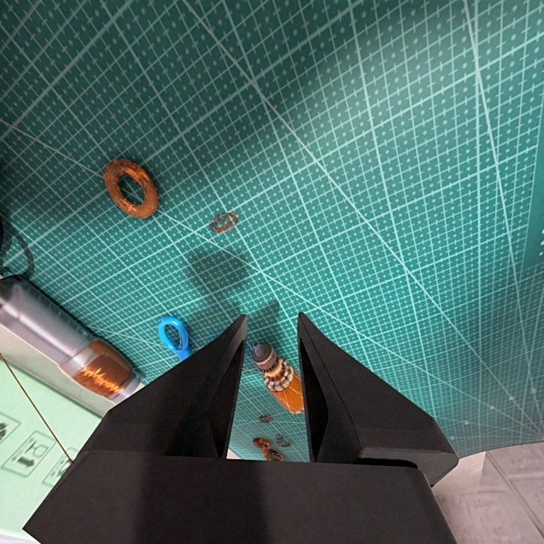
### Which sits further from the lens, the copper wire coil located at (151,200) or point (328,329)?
point (328,329)

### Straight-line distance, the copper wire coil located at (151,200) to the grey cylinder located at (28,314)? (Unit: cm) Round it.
roughly 15cm

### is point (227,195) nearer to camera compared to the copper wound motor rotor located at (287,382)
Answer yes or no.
yes

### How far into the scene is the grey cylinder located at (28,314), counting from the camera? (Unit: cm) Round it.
roughly 16cm

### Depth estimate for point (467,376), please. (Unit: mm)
roughly 205mm

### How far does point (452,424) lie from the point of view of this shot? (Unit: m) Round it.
roughly 0.25m

